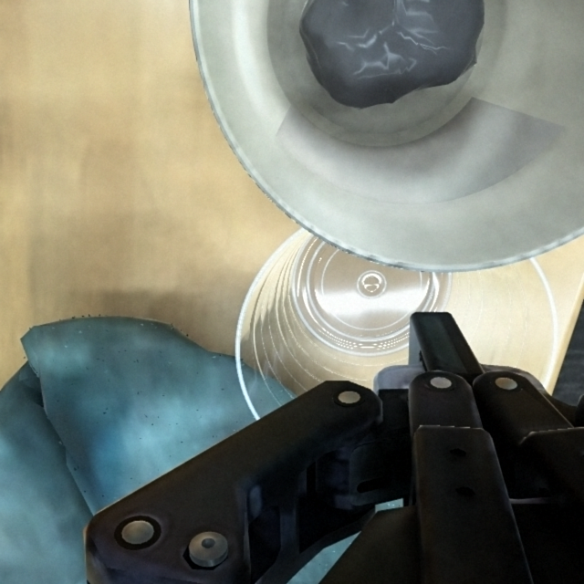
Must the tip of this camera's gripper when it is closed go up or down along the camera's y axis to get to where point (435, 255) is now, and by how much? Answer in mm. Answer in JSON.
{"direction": "up", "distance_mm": 22}

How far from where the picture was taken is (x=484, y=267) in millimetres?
126

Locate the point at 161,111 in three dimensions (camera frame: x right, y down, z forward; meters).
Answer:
(-0.047, -0.065, 0.229)

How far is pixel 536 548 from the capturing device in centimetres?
8.5

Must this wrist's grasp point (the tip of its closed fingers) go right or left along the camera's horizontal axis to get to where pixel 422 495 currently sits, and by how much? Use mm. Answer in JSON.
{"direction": "left", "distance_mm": 18}

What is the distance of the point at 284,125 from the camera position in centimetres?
17.6

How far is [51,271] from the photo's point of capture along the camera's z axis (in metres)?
0.250

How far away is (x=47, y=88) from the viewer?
8.90 inches

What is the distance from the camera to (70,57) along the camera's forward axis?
8.75 inches

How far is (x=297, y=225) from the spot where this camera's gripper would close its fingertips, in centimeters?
9.2

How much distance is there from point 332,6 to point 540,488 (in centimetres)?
14.7

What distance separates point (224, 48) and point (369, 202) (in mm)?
52

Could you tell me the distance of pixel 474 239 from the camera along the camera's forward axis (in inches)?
5.37

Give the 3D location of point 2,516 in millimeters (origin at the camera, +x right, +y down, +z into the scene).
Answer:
(-85, 66, 184)

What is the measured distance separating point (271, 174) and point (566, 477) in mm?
76

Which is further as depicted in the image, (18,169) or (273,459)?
(18,169)

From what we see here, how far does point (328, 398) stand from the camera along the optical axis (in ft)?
0.383

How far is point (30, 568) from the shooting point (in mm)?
190

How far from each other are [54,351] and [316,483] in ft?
0.339

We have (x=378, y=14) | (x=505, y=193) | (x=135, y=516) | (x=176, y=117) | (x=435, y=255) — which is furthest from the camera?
(x=176, y=117)

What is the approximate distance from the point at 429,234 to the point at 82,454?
0.123 m

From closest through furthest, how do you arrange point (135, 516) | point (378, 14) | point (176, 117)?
1. point (135, 516)
2. point (378, 14)
3. point (176, 117)

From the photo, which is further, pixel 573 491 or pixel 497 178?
pixel 497 178

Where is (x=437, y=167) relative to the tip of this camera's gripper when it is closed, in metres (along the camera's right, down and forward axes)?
(0.008, -0.052, 0.021)

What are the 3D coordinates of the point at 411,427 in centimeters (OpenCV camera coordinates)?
(2.1, 2.4, 11.2)

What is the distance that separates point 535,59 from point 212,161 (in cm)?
11.5

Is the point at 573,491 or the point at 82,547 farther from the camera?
the point at 82,547
